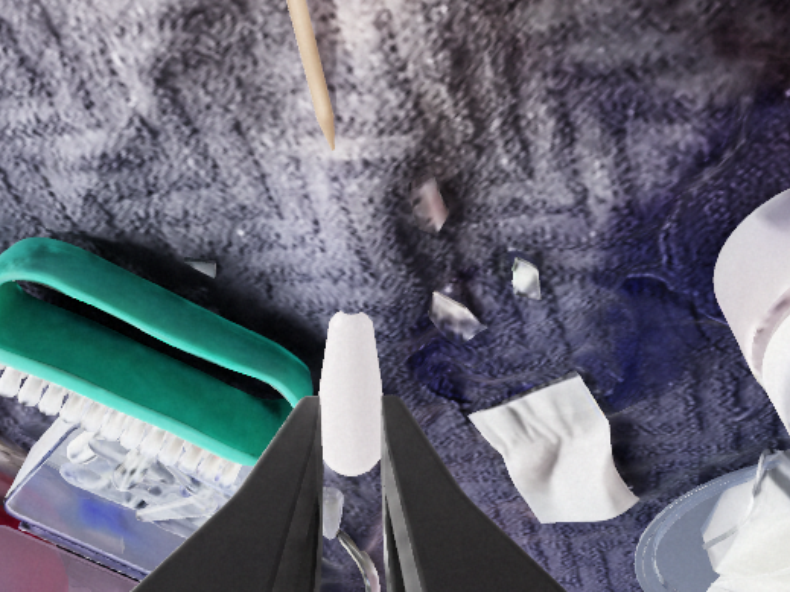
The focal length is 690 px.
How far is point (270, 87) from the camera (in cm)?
15.1
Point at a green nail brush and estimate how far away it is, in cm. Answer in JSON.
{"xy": [58, 265], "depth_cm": 16.9}
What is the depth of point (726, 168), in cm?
15.1
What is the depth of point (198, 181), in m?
0.168
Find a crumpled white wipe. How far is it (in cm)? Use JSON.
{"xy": [535, 449], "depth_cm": 20.8}
